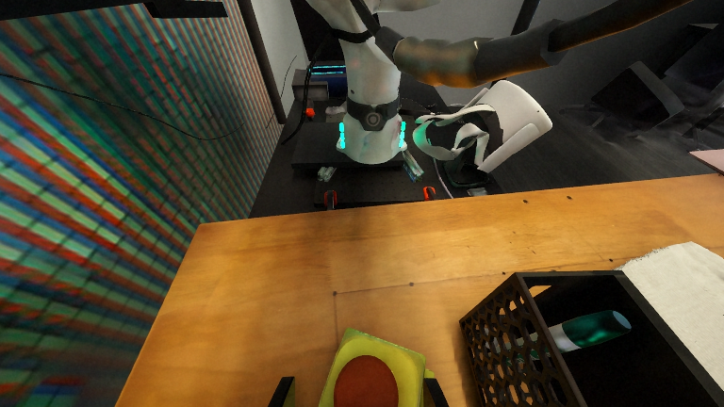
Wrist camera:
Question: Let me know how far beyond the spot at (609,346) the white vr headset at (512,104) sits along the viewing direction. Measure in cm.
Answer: 26.4

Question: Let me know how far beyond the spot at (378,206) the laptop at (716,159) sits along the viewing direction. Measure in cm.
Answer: 5.8

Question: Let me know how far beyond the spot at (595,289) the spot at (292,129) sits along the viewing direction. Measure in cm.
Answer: 59.1

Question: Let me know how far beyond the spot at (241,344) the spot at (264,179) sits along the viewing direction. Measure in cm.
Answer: 34.1

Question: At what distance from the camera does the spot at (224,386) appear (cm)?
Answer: 22.5

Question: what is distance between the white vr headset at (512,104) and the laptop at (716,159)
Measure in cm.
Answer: 43.6

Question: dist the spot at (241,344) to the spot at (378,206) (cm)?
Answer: 26.3

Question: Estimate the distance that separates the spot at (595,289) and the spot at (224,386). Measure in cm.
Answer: 34.8

